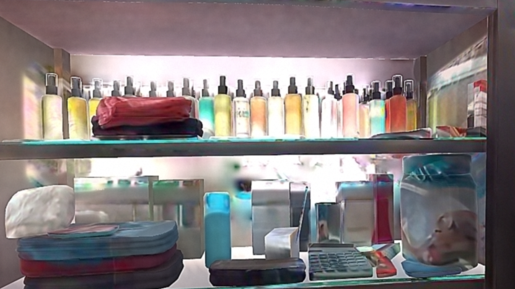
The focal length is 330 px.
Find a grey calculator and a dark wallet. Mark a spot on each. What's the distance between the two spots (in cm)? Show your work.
Grey calculator: at (326, 265), depth: about 64.0 cm
Dark wallet: at (238, 270), depth: about 60.1 cm
Offset in the image plane: about 16.3 cm
Depth offset = 64.0 - 60.1 = 3.9 cm
Total distance = sqrt(offset in the image plane^2 + depth offset^2) = sqrt(16.3^2 + 3.9^2) = 16.8 cm
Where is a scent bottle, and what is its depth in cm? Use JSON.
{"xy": [310, 96], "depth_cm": 78.5}
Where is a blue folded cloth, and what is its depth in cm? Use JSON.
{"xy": [83, 246], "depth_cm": 56.4}
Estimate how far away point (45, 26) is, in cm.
67.7
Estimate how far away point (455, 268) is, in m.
0.62
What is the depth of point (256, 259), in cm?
65.5
